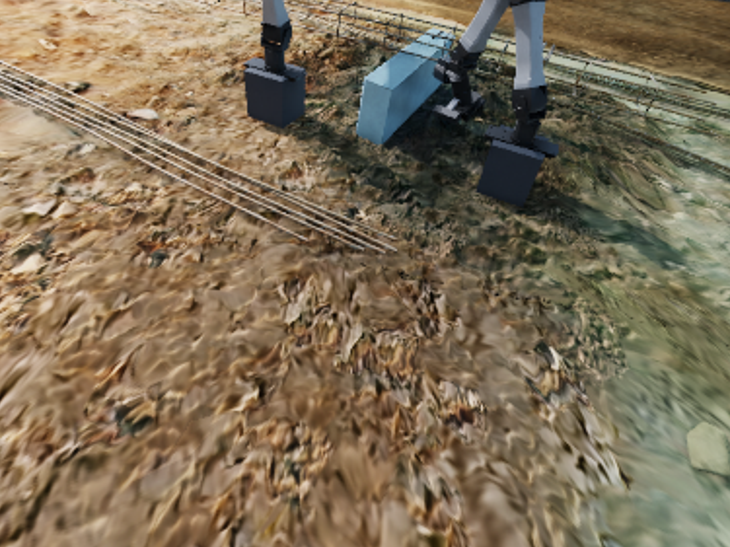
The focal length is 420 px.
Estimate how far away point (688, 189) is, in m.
1.39
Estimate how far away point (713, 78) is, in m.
2.35
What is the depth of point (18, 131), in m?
1.21
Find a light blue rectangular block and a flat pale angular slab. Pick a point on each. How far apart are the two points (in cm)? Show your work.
Light blue rectangular block: pixel (384, 98), depth ≈ 126.0 cm
Flat pale angular slab: pixel (709, 437), depth ≈ 72.1 cm
Gap across the image ≈ 93.2 cm
Depth gap = 126.0 − 72.1 = 53.9 cm
Total distance = √(gap across the image² + depth gap²) = √(93.2² + 53.9²) = 107.7 cm
